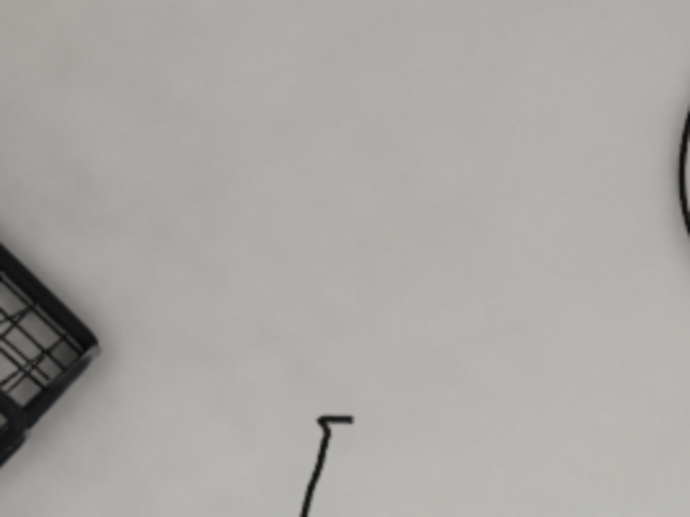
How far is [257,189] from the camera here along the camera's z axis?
162mm

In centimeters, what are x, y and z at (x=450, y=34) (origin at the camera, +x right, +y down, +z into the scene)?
(2.6, -5.8, 16.3)

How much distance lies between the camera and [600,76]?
0.17 m

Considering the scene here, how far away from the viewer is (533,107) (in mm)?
169

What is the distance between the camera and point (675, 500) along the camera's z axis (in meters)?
0.19

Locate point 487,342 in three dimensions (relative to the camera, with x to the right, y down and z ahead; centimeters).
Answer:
(4.3, 2.9, 17.7)

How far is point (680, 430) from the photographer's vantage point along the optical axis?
18.9cm

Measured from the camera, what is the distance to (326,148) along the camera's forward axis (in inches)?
6.41

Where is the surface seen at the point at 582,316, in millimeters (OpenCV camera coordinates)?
(71, 21, 179)

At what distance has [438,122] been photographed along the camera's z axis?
166 millimetres

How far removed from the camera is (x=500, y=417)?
18.1cm

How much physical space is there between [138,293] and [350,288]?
6.5 centimetres

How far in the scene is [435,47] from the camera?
0.16 m
